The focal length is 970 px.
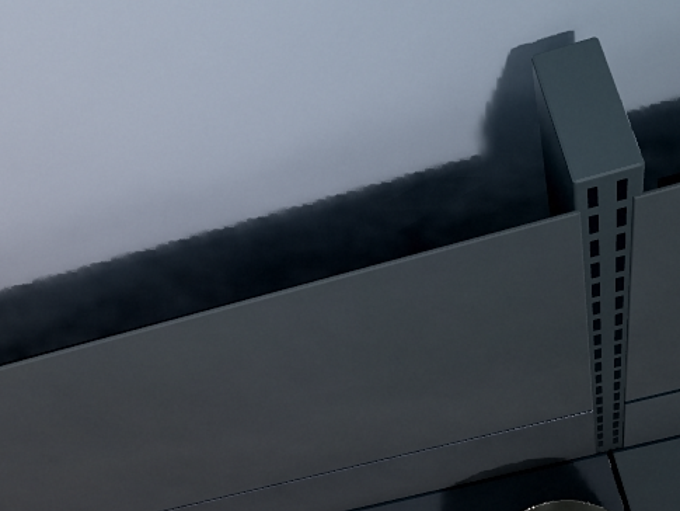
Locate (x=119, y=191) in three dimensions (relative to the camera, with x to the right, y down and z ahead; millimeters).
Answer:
(-107, -31, 466)

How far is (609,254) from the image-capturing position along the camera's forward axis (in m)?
0.435

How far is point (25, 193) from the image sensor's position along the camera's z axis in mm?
451

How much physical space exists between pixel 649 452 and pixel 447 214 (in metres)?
0.328

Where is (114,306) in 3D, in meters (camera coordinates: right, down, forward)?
(-0.139, 0.031, 0.593)

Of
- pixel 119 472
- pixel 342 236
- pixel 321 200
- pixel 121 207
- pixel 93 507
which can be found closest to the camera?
pixel 121 207

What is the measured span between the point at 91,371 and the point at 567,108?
0.243 metres

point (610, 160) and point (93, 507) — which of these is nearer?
point (610, 160)

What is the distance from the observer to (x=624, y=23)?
415 mm

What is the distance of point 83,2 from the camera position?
34.0 centimetres

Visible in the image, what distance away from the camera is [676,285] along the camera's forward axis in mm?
479

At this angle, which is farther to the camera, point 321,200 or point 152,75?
point 321,200

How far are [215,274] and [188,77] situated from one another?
20.2 centimetres

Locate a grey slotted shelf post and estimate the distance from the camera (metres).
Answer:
[568, 86], 0.385 metres

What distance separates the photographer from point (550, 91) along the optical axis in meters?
0.386

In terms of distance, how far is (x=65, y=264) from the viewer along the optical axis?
0.528 meters

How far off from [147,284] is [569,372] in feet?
0.835

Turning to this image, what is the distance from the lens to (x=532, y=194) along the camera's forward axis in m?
0.556
